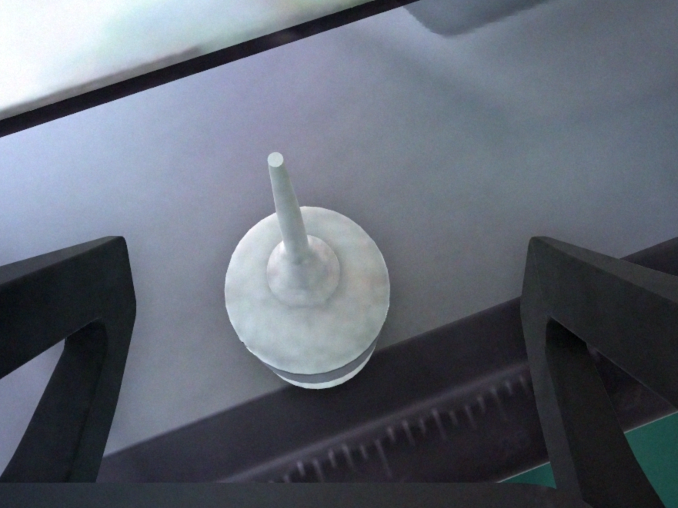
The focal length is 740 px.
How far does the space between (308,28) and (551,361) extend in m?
0.101

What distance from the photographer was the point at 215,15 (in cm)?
17.1

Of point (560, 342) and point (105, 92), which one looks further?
point (105, 92)

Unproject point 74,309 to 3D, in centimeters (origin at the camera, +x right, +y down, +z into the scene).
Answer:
(-3.4, 0.7, 9.4)

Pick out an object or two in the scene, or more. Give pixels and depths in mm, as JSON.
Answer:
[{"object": "pale bottle-shaped container", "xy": [357, 319], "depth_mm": 103}]

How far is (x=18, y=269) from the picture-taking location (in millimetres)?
85

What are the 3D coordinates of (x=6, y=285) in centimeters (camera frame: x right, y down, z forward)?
(-3.5, 0.3, 7.7)

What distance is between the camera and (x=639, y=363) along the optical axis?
0.247ft

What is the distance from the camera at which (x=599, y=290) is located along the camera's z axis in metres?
0.085

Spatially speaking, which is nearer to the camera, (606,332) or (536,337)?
(606,332)

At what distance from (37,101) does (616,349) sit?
0.137 metres

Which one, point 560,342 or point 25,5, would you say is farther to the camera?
point 25,5

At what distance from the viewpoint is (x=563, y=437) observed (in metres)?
0.099

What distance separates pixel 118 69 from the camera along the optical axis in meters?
0.168

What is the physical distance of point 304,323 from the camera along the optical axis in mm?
101

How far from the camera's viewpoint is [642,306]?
0.074 metres

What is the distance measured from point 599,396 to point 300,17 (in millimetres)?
112
